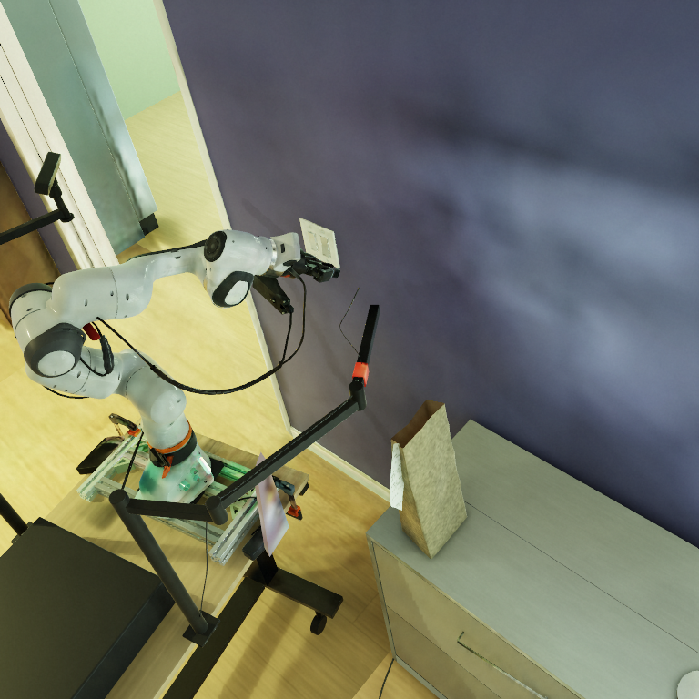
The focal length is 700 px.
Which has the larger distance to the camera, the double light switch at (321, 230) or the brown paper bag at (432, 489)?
Checking the double light switch at (321, 230) against the brown paper bag at (432, 489), the farther from the camera turns out to be the double light switch.

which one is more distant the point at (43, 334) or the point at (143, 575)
In this photo, of the point at (43, 334) and the point at (143, 575), the more distant one is the point at (143, 575).

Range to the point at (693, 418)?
The depth at the point at (693, 418) is 4.7 feet.

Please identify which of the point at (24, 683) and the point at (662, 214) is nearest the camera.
In the comparison between the point at (24, 683) and the point at (662, 214), the closer to the camera is the point at (662, 214).

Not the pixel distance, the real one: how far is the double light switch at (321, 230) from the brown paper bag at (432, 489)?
The vector from the double light switch at (321, 230) to the brown paper bag at (432, 489) has a length of 2.5 feet.

